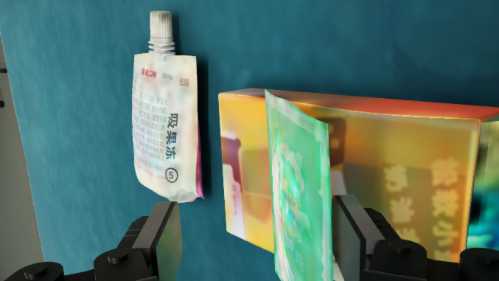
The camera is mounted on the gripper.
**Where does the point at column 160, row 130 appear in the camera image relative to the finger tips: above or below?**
Above.

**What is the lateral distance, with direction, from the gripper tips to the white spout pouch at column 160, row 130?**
62 mm left.

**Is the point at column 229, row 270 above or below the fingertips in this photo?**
Below.

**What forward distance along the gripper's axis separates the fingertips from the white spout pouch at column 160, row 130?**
Around 159 mm.

